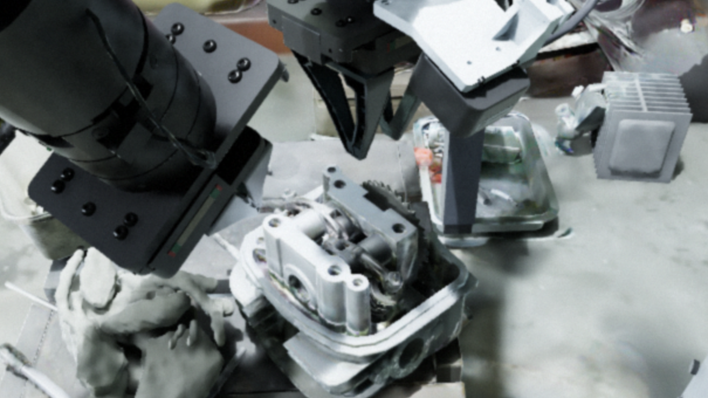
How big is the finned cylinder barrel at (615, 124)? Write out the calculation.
True size ≈ 18.1 cm
Edges: (559, 121), (687, 130)
Apparent size = √((687 - 559)² + (130 - 121)²) = 128 px
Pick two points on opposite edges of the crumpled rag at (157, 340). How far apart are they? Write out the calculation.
True size ≈ 9.3 cm
Edges: (76, 361), (224, 323)
Apparent size = √((224 - 76)² + (361 - 323)²) = 153 px
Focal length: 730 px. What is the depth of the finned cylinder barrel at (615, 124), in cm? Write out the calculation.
Distance from the camera = focal length · true size / apparent size = 730 · 18.1 / 128 = 103.2 cm
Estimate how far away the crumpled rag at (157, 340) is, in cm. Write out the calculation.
Distance from the camera = focal length · true size / apparent size = 730 · 9.3 / 153 = 44.4 cm
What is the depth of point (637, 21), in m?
1.11
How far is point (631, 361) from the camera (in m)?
0.87
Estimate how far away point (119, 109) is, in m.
0.24
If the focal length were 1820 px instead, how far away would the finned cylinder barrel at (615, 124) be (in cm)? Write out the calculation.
Distance from the camera = focal length · true size / apparent size = 1820 · 18.1 / 128 = 257.4 cm
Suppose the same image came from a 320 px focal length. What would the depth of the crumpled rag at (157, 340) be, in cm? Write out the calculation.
Distance from the camera = focal length · true size / apparent size = 320 · 9.3 / 153 = 19.5 cm
